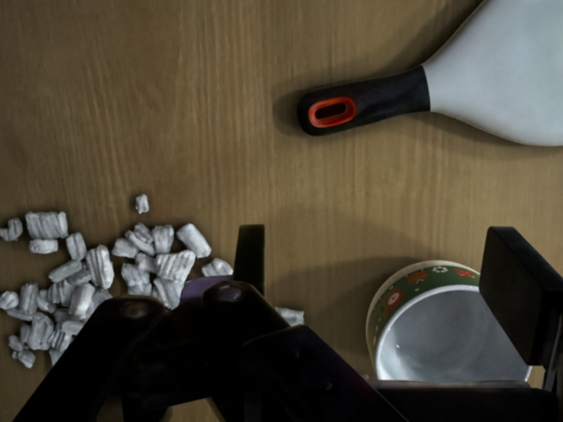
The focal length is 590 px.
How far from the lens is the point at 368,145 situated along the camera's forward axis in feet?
1.611

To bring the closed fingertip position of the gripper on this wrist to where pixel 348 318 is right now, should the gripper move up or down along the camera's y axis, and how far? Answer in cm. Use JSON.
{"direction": "down", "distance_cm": 8.6}

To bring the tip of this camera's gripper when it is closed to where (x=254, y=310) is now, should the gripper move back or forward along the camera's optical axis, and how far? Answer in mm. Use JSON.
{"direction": "back", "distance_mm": 59}

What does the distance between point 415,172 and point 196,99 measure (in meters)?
0.192

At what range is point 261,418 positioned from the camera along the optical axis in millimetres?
102

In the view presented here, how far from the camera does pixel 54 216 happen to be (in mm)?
494

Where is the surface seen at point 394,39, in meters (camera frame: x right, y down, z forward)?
(0.090, -0.136, 0.470)

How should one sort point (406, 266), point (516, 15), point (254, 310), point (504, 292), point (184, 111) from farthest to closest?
point (406, 266)
point (184, 111)
point (516, 15)
point (504, 292)
point (254, 310)

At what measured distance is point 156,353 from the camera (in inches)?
4.53

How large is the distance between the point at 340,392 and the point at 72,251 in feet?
1.492

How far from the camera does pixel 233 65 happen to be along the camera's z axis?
18.65 inches

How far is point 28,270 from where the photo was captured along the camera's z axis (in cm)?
51.7

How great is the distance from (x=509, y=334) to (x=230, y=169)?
366 mm

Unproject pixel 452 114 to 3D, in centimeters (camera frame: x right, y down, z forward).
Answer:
(13.2, -7.5, 45.7)

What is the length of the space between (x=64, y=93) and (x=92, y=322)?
41.0cm

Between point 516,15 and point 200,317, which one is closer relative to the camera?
point 200,317

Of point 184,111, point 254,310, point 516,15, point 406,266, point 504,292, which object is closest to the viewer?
point 254,310

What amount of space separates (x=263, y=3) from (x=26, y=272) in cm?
30.7

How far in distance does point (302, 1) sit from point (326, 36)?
0.108 feet

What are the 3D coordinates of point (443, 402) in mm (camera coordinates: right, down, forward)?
(27, 31, 97)

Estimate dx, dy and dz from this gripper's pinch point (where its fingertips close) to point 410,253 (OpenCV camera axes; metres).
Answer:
(0.086, 0.027, 0.340)

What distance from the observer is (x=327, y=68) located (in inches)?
18.70

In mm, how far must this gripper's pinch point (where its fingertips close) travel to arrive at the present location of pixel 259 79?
327

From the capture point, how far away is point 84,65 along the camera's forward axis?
1.552ft

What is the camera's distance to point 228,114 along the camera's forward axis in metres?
0.484

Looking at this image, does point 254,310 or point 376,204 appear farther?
point 376,204

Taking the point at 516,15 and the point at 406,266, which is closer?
the point at 516,15
